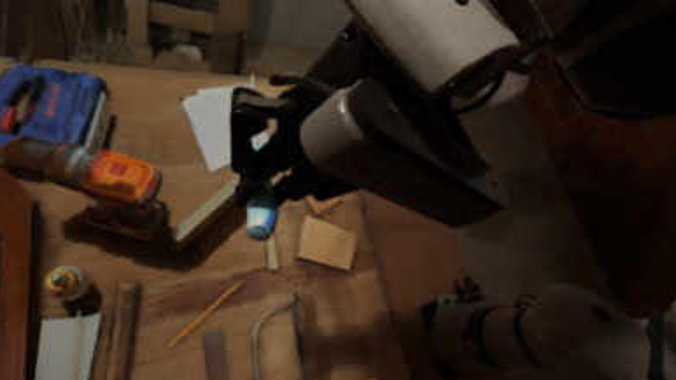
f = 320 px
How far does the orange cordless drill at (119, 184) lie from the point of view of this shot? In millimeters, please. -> About 382 millimeters
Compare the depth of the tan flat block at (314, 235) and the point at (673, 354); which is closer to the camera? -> The point at (673, 354)
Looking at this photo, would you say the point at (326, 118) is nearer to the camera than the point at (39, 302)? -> Yep
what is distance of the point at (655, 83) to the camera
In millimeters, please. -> About 180 millimeters
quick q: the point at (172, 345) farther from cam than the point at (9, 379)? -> Yep
